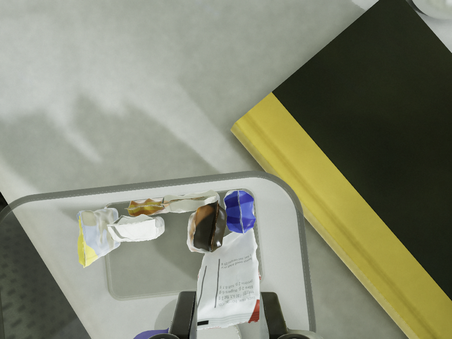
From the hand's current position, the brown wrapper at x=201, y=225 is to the left.
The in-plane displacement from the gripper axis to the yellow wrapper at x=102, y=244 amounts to 9.0 centimetres to the left and 1.8 centimetres down.
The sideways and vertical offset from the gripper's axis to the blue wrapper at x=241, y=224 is 1.0 centimetres to the right and 0.5 centimetres up.
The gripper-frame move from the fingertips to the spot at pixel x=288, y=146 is 4.6 centimetres to the right, 5.2 centimetres up and 15.9 centimetres forward.
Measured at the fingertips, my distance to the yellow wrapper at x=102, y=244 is 16.6 centimetres.
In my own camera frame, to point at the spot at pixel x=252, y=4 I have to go up.
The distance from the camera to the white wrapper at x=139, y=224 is 27.8 centimetres.
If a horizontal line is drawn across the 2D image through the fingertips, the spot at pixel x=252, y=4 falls above it.
